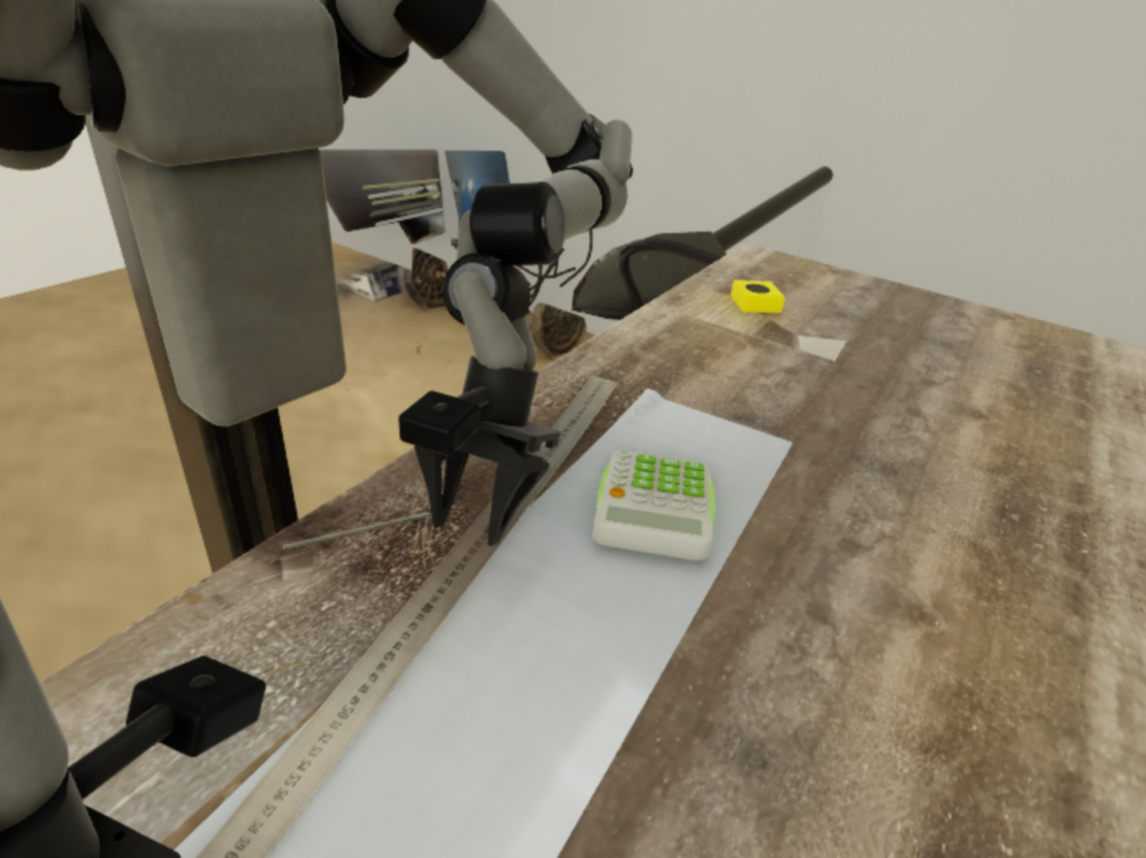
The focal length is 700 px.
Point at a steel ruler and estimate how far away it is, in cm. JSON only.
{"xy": [276, 812], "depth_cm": 41.0}
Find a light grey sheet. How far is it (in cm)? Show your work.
Pixel: (495, 690)
Edges: (406, 672), (586, 806)
Span in the image = √((586 − 406)² + (806 − 672)²) = 224 px
True span ≈ 15.6 cm
Distance from the camera = focal length × true span / span in the image = 700 × 15.6 / 224 = 48.8 cm
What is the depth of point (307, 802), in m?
0.416
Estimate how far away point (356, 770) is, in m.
0.437
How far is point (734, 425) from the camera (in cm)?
82.4
